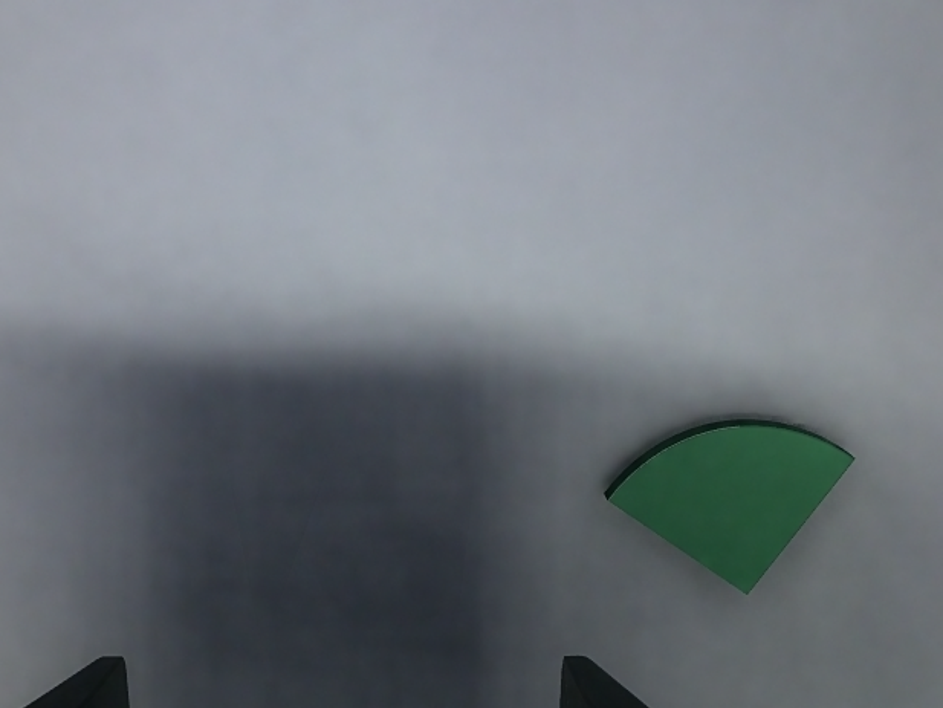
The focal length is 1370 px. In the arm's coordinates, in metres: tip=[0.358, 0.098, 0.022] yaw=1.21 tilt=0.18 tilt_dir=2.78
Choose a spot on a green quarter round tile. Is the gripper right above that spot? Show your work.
Green quarter round tile: at (688, 490)
Where the gripper would land: (355, 573)
Error right in the image: about 0.048 m
Error up in the image: about 0.014 m
Image right, in the arm's axes = (cos(yaw), sin(yaw)) = (cos(1.21), sin(1.21)) = (0.353, 0.936)
Image up, in the arm's axes = (-sin(yaw), cos(yaw)) = (-0.936, 0.353)
Move = error right * image right + error up * image up = 0.048 * (0.353, 0.936) + 0.014 * (-0.936, 0.353) = (0.004, 0.050) m
New position = tip + move = (0.358, 0.098) + (0.004, 0.050) = (0.362, 0.148) m
Distance to move = sqrt(0.004^2 + 0.050^2) = 0.050 m
Lined up (within 0.02 m)? 0.050 >= 0.02, so no
